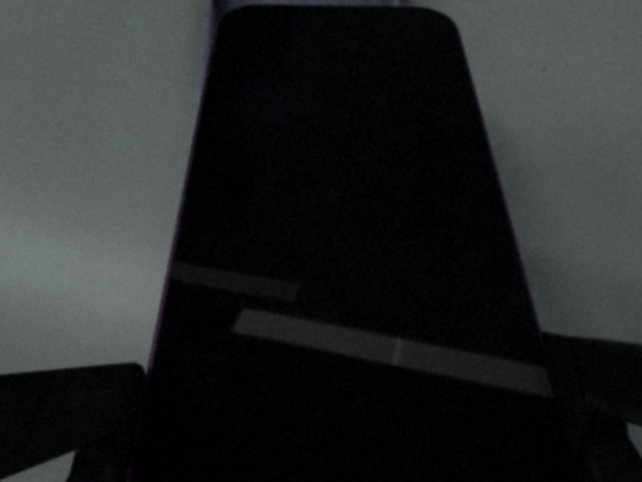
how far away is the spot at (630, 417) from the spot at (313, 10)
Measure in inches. 5.3 inches
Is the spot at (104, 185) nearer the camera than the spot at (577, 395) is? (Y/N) N
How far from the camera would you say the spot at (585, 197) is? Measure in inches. 7.5 inches
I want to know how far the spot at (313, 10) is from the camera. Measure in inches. 6.0 inches
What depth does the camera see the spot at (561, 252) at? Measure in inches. 7.3 inches
